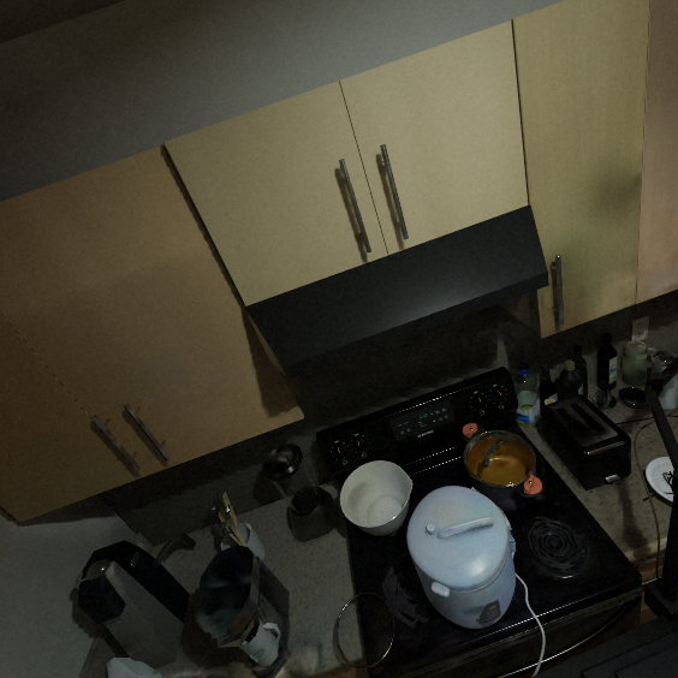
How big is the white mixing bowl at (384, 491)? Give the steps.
Physical size ≈ 24.9 cm
Edges: (360, 528), (393, 463)
Apparent size = √((393 - 360)² + (528 - 463)²) = 73 px
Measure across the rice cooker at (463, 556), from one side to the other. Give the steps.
Physical size ≈ 26.3 cm
Edges: (418, 575), (513, 537)
Apparent size = √((513 - 418)² + (575 - 537)²) = 102 px
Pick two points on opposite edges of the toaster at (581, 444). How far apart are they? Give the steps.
Physical size ≈ 22.4 cm
Edges: (561, 461), (611, 420)
Apparent size = √((611 - 561)² + (461 - 420)²) = 65 px
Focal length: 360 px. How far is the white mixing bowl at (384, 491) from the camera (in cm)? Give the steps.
Distance = focal length · physical size / apparent size = 360 · 24.9 / 73 = 122.8 cm
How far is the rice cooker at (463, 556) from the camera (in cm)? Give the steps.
Distance = focal length · physical size / apparent size = 360 · 26.3 / 102 = 92.8 cm
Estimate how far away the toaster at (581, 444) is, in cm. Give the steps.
Distance = focal length · physical size / apparent size = 360 · 22.4 / 65 = 124.1 cm
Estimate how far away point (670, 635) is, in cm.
81.8
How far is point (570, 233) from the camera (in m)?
0.927
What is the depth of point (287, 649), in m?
1.075
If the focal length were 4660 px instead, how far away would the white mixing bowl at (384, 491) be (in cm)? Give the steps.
Distance = focal length · physical size / apparent size = 4660 · 24.9 / 73 = 1589.5 cm
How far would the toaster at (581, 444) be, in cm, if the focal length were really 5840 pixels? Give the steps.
Distance = focal length · physical size / apparent size = 5840 · 22.4 / 65 = 2012.6 cm
